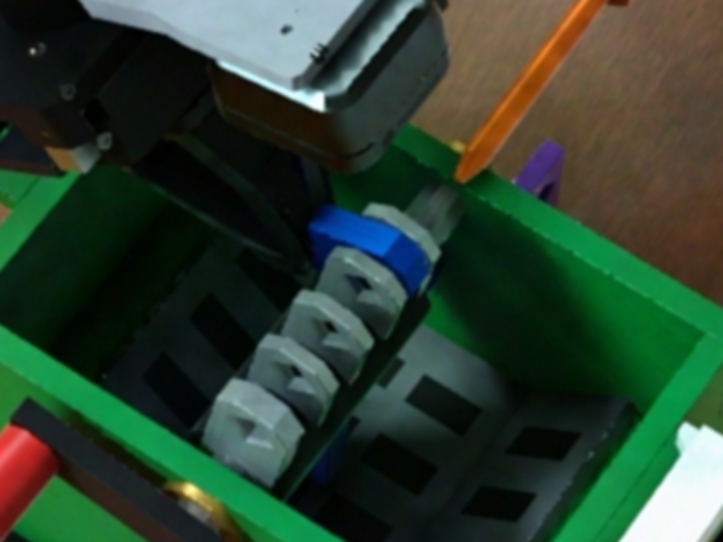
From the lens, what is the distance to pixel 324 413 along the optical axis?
0.931 metres

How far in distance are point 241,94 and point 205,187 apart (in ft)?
0.319

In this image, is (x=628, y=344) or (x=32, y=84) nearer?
(x=32, y=84)

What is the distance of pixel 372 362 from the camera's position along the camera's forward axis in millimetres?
947

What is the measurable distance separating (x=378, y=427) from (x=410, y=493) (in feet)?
0.069

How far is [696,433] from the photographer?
3.041 feet

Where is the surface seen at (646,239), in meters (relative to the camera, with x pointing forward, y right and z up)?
(1.092, 0.080, 0.009)

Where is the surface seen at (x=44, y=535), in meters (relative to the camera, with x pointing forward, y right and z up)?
(1.021, -0.084, -0.070)

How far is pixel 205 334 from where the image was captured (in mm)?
1026

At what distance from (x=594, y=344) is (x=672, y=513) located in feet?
0.287

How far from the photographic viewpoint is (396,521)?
3.340ft

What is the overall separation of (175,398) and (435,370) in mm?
72

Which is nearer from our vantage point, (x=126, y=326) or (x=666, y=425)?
(x=666, y=425)

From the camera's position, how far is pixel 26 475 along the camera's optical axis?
3.027ft

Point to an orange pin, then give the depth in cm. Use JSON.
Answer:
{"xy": [578, 18], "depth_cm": 98.0}

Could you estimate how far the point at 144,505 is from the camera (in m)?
0.924

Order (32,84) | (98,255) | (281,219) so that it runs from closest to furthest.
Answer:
(32,84) < (281,219) < (98,255)

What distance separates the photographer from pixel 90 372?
3.316 ft
